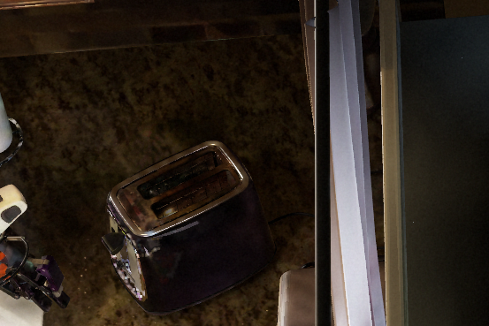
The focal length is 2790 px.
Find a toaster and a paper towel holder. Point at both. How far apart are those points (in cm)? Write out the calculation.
Toaster: pixel (161, 250), depth ~ 438.2 cm
Paper towel holder: pixel (13, 132), depth ~ 479.4 cm
Offset across the image ~ 32.3 cm
Depth offset = 479.4 - 438.2 = 41.2 cm
Distance = sqrt(offset across the image**2 + depth offset**2) = sqrt(32.3**2 + 41.2**2) = 52.4 cm
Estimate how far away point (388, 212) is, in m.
2.911
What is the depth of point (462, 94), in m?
3.072
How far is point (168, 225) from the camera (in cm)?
437.1
